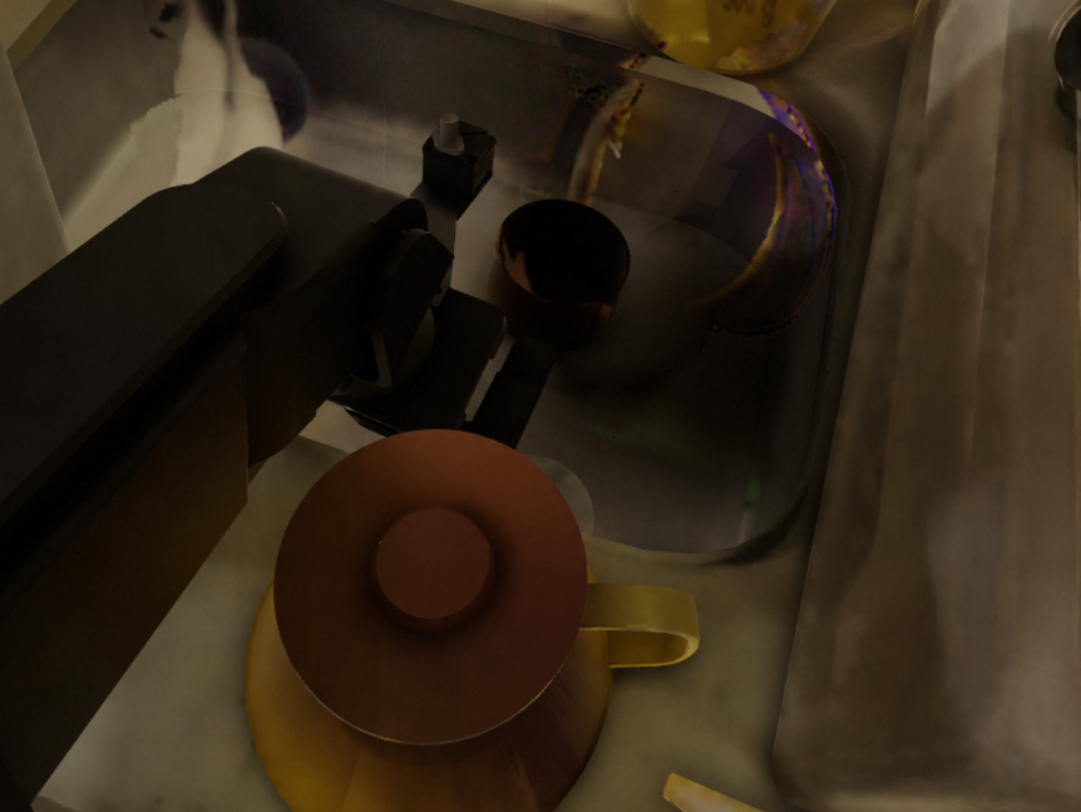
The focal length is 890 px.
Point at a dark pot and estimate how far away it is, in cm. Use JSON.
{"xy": [543, 270], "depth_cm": 54.1}
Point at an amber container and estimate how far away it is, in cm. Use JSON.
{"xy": [394, 624], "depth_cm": 21.9}
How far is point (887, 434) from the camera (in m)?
0.295
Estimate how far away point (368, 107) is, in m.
0.571
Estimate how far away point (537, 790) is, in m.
0.266
